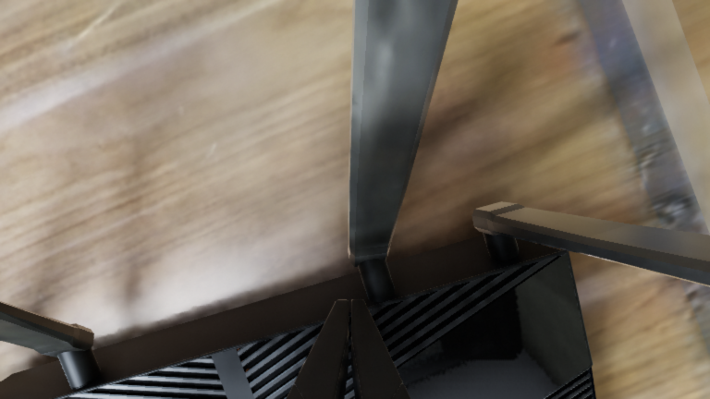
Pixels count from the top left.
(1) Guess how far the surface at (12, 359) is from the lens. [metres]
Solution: 0.193 metres
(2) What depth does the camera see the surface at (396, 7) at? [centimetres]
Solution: 6.1 centimetres
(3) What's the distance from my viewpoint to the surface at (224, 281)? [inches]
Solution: 7.3 inches
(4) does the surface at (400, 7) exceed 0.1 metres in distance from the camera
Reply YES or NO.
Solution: NO
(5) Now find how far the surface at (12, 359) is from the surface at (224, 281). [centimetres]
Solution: 11.1 centimetres
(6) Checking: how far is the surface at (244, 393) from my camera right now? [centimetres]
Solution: 15.3 centimetres
